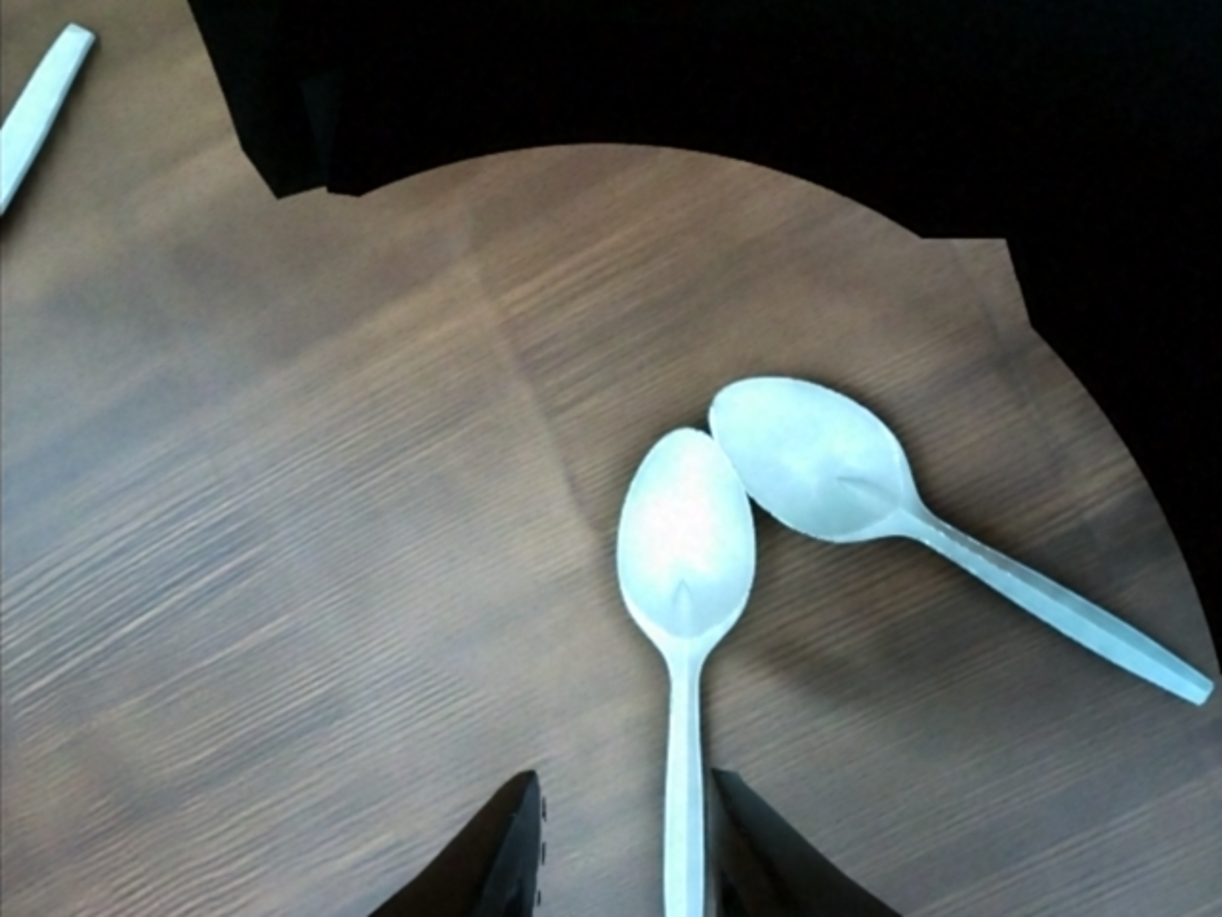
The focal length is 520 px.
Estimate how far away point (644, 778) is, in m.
0.154
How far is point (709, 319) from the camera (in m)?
0.150
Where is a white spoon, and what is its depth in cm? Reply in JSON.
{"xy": [858, 493], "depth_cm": 14.4}
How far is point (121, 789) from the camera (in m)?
0.156
